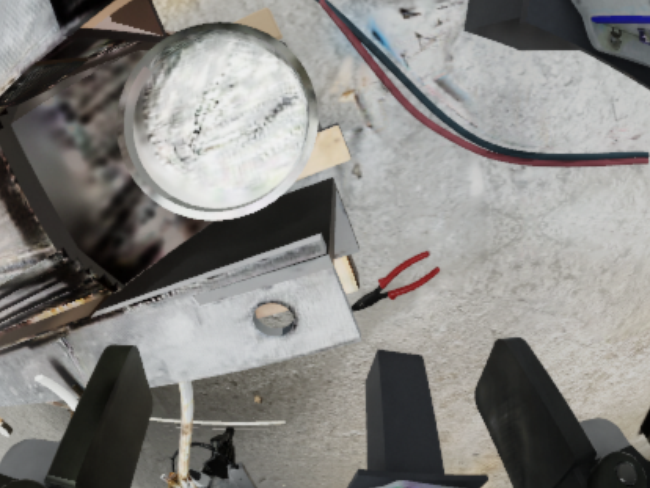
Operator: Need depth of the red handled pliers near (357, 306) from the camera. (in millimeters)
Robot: ~789 millimeters
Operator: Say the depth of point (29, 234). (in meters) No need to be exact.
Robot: ~0.10 meters
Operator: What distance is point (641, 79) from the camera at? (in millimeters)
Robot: ~243 millimeters
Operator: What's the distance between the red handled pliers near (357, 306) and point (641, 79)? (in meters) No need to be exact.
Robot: ~0.66 meters
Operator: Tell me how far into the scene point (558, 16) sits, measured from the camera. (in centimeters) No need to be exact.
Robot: ~23 centimeters
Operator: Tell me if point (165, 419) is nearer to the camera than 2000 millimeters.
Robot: yes
